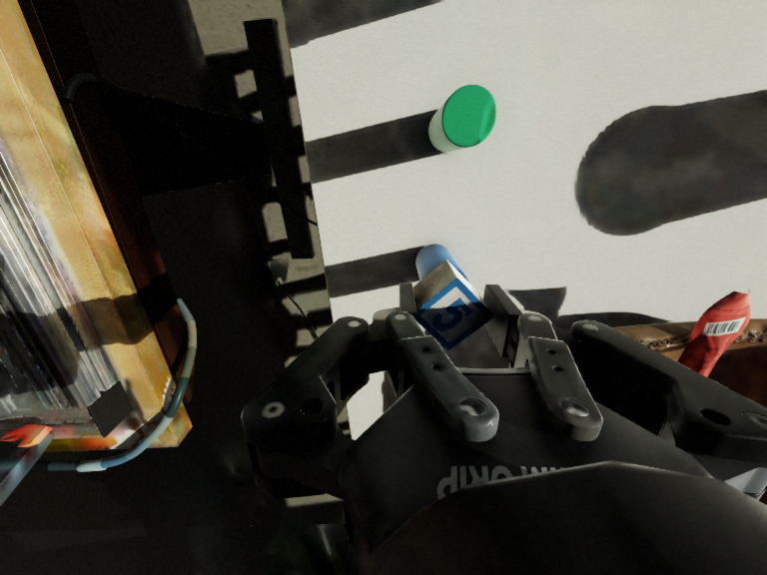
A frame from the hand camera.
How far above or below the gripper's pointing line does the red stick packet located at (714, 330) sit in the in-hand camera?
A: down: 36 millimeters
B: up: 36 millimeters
A

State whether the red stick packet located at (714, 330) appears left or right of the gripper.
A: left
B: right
B

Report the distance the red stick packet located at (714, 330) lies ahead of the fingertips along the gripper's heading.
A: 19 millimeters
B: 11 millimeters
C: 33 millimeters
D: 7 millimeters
C

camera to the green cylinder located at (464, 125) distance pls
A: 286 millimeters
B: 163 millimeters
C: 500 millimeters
B

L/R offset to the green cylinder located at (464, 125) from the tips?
right: 7 millimeters

